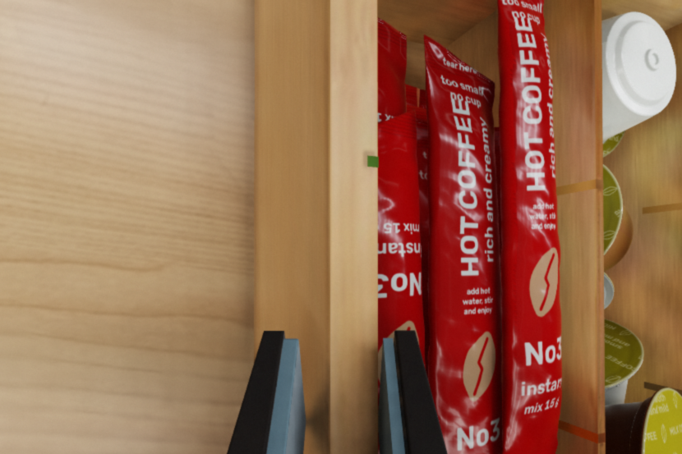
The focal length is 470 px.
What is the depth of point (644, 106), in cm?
16.0
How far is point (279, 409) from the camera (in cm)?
8.2
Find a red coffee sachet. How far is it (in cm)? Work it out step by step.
Location: (522, 137)
Edge pixels: (501, 250), (560, 250)
Apparent size = 560 - 501 = 59 px
Physical size ≈ 1.7 cm
Depth = focal length * physical size / apparent size = 470 * 1.7 / 59 = 13.5 cm
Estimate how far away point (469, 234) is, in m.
0.125
